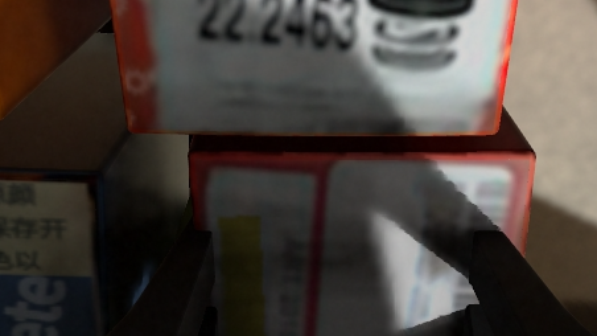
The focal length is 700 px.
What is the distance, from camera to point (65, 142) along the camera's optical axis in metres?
0.13

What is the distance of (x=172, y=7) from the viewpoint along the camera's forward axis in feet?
0.32

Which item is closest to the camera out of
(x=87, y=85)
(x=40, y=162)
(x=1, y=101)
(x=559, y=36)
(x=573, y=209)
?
(x=1, y=101)

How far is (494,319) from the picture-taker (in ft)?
0.34

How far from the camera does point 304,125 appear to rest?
106 mm

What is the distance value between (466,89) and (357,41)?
0.059 ft

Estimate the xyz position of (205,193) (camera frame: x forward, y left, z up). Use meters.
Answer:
(0.112, 0.015, -0.004)

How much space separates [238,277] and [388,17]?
0.05m

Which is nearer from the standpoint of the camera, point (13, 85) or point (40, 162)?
point (13, 85)

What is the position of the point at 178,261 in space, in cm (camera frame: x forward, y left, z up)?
(10.7, 1.8, -1.4)

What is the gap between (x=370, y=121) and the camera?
0.10m

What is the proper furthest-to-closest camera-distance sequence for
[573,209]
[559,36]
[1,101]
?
[573,209] → [559,36] → [1,101]

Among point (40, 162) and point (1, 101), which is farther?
point (40, 162)

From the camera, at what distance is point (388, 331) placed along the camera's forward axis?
0.408 feet

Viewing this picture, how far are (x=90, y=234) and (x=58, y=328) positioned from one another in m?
0.02

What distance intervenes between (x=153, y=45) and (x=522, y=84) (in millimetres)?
131

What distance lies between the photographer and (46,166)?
0.383 ft

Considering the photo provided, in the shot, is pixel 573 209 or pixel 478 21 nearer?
pixel 478 21

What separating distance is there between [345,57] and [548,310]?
0.04m

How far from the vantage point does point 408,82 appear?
102 mm

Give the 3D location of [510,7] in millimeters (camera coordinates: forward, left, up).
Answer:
(96, -29, 22)

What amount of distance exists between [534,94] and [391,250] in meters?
0.11

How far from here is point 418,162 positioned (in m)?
0.11
